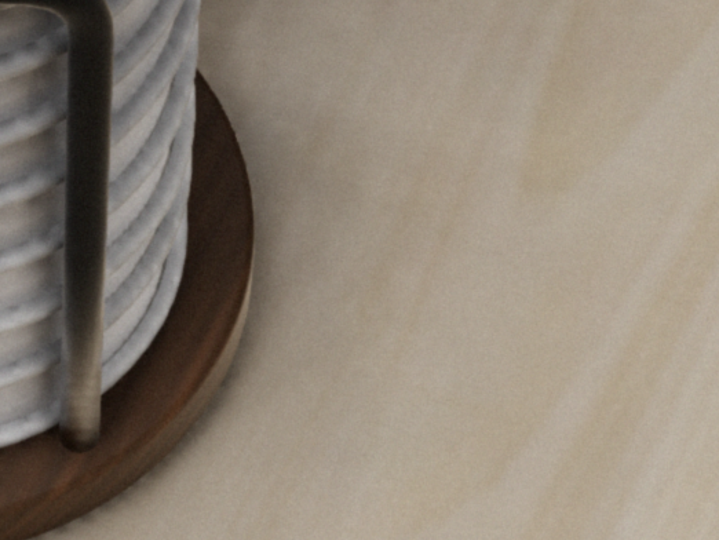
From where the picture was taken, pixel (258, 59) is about 63 cm away.
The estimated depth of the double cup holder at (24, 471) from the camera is 57 cm.
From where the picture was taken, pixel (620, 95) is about 63 cm away.
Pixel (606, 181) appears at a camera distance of 62 cm.
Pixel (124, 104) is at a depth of 53 cm.
